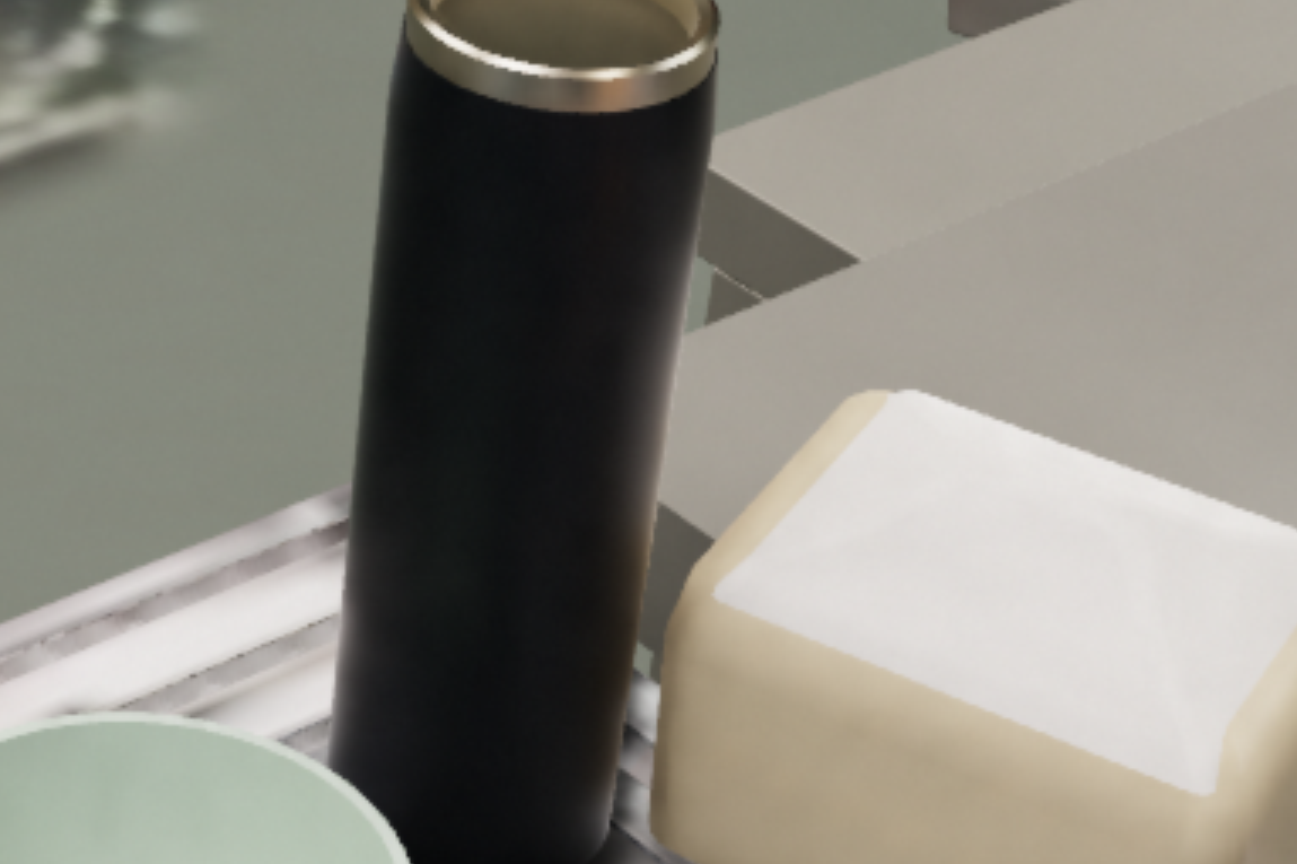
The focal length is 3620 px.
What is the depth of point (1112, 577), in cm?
72.7
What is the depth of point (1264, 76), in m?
1.11
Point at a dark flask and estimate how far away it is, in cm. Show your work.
Position in the image: (513, 171)
Endpoints: (359, 393), (667, 437)
Size in the image = √((667 - 359)² + (437 - 393)²) = 311 px
True size ≈ 6.3 cm
Depth = focal length · true size / size in the image = 3620 · 6.3 / 311 = 73.3 cm
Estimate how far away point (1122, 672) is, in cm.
71.8
